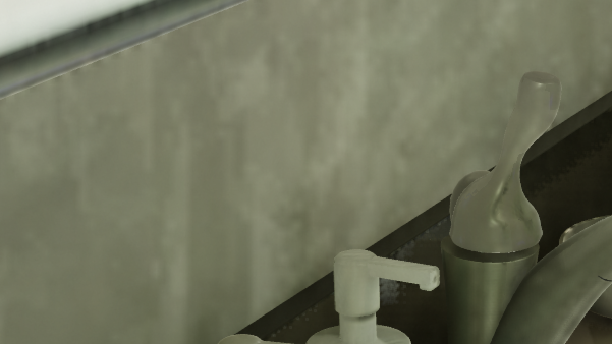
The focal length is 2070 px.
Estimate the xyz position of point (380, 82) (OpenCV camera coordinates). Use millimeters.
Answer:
(48, -57, 1332)

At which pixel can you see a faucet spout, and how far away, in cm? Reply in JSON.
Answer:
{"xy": [552, 318], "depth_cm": 119.0}

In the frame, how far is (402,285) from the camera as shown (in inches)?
52.84

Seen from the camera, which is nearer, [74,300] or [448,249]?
[74,300]

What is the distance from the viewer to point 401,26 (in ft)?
4.424

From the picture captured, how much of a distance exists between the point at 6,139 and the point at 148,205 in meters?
0.134

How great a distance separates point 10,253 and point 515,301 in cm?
32.9

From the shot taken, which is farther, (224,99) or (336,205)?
(336,205)

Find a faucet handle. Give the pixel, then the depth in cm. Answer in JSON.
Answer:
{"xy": [476, 207], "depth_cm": 119.5}

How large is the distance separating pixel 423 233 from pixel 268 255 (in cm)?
16.2

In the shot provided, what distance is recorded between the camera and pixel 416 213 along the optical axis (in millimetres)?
1402

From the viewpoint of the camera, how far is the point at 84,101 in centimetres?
104.9

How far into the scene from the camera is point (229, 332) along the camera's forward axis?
1203 mm

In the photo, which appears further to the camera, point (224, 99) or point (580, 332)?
point (580, 332)

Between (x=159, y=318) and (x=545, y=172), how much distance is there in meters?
0.477

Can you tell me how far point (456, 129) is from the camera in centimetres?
144.1

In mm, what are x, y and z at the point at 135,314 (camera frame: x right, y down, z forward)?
(-92, 77, 1115)

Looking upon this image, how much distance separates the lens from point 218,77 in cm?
115.9

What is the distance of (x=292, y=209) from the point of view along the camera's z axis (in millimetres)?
1251
